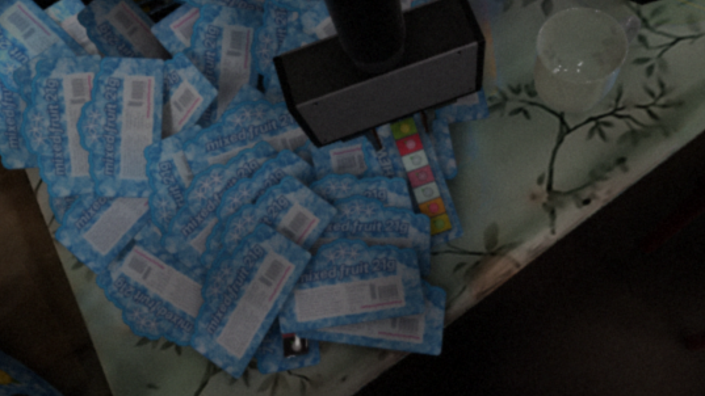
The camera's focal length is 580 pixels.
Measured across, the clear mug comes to 0.085 m.
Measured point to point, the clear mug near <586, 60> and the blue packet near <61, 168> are 0.568 m apart.
